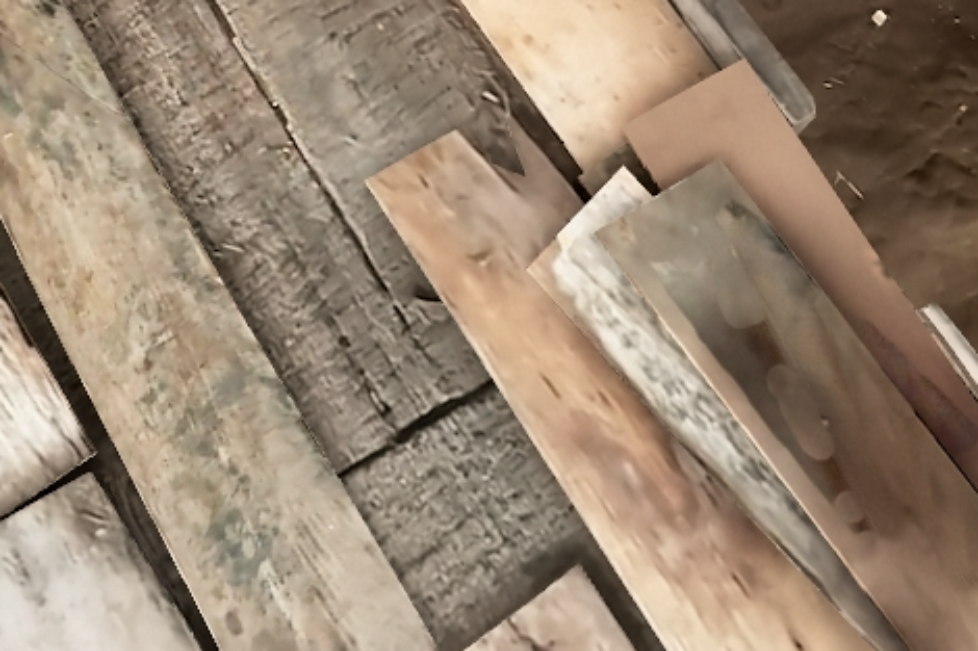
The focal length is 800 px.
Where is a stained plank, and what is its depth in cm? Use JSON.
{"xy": [273, 625], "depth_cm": 32.9}
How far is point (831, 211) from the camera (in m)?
0.354
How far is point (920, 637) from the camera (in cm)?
31.1
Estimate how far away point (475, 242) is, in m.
0.363
